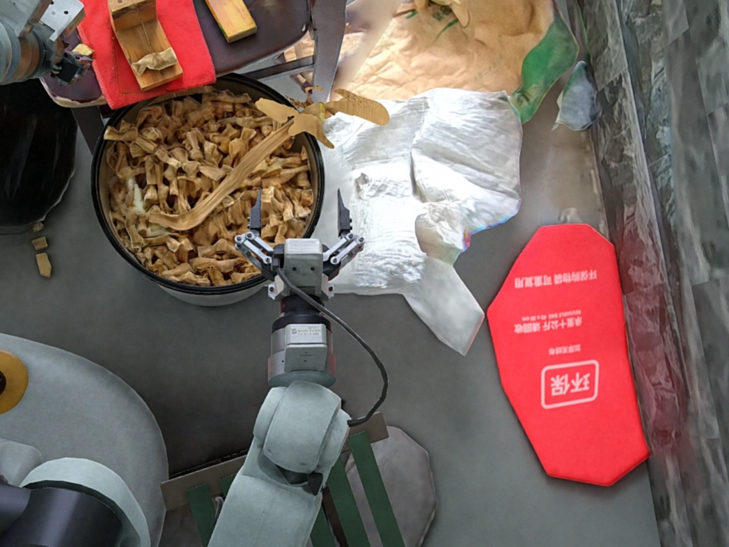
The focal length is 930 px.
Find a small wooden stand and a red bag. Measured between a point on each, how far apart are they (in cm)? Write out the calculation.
Small wooden stand: pixel (145, 30), depth ≈ 128.4 cm
Red bag: pixel (560, 414), depth ≈ 175.3 cm
Offset across the image ≈ 88.9 cm
Depth offset = 175.3 - 128.4 = 46.9 cm
Distance = sqrt(offset across the image^2 + depth offset^2) = sqrt(88.9^2 + 46.9^2) = 100.5 cm
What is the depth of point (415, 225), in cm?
153.5
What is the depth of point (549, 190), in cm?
186.3
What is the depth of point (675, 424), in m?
1.66
